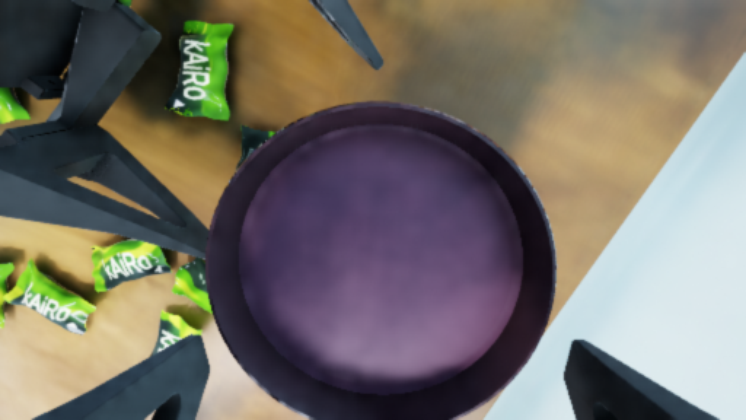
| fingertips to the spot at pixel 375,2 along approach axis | 5.0in. |
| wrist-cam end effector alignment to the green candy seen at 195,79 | Left by 3.6in, up by 2.3in. |
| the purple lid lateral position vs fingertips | Right by 0.1in. |
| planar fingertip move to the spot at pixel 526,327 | Right by 1.6in, up by 0.2in. |
